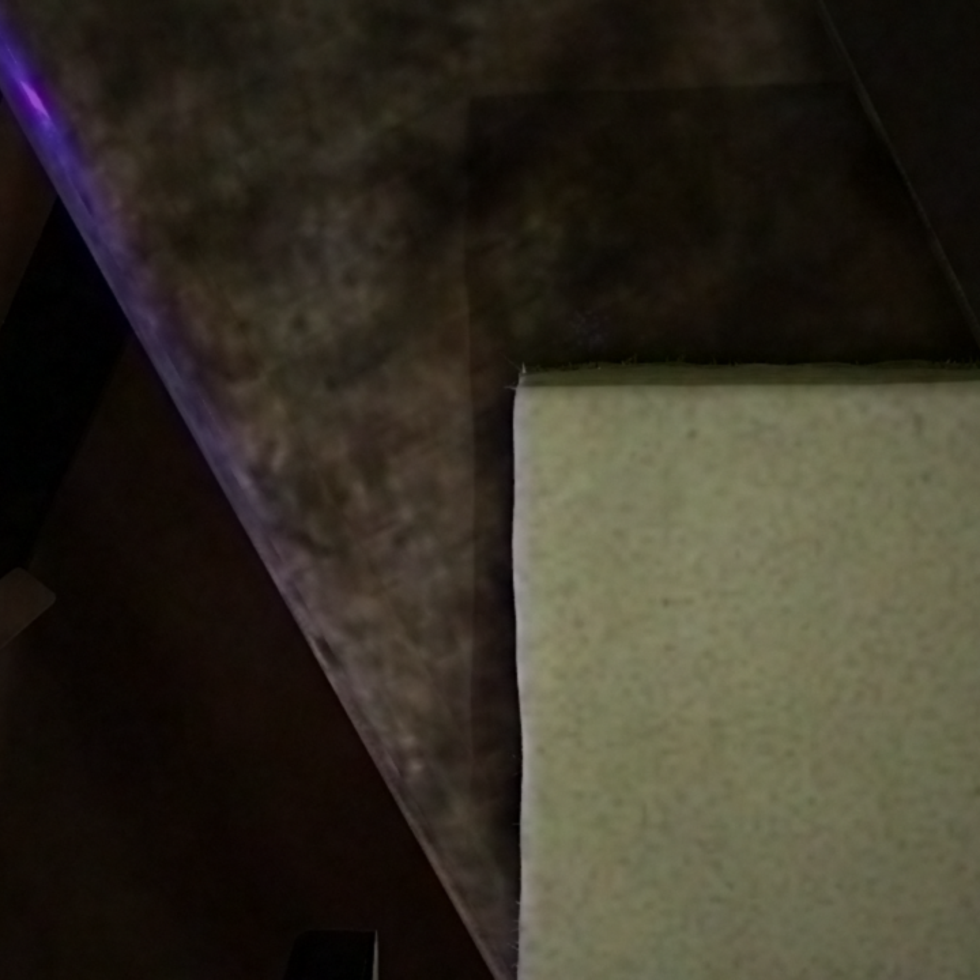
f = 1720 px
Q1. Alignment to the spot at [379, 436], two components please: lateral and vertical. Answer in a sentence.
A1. The offset is 50 mm to the left and 43 mm up.

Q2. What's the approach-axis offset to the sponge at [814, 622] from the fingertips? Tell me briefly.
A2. 37 mm.

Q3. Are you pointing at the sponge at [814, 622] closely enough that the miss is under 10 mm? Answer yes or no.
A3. no

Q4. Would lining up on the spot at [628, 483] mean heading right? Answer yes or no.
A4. no

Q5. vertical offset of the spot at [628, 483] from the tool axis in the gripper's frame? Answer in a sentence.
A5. Nudge it 41 mm up.

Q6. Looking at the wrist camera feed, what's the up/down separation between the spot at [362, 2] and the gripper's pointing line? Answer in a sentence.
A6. I'd say 97 mm up.

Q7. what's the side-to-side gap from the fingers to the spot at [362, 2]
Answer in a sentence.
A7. I'd say 51 mm to the left.

